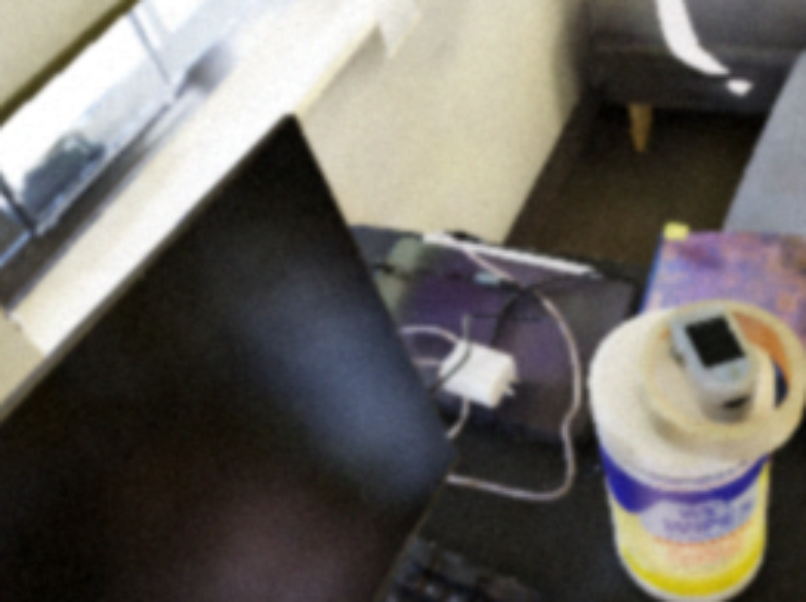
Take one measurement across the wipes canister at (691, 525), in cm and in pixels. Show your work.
Real size ≈ 10.5 cm
Endpoints: (611, 517), (765, 534)
Size in the image = √((765 − 611)² + (534 − 517)²) = 155 px
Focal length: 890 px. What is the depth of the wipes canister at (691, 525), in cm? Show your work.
Distance = focal length × real size ÷ size in the image = 890 × 10.5 ÷ 155 = 60.3 cm
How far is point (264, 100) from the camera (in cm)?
110.6
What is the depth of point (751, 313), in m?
0.508
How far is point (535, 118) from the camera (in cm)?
186.7
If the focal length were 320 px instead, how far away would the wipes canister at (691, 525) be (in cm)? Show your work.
Distance = focal length × real size ÷ size in the image = 320 × 10.5 ÷ 155 = 21.7 cm
